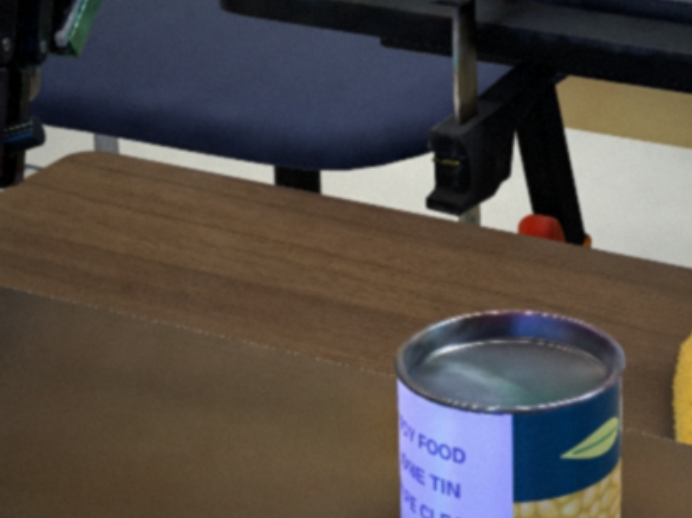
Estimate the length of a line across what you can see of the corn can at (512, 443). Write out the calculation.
True span ≈ 6.2 cm
Opposite edges: (398, 443), (619, 443)
Apparent span = 619 - 398 = 221 px
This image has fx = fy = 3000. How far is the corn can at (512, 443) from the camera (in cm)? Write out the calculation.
Distance from the camera = focal length × true span / apparent span = 3000 × 6.2 / 221 = 84.2 cm
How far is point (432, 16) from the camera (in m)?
1.500
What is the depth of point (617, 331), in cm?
130.1
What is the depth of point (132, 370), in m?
0.969
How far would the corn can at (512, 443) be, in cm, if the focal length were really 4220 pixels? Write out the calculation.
Distance from the camera = focal length × true span / apparent span = 4220 × 6.2 / 221 = 118.4 cm
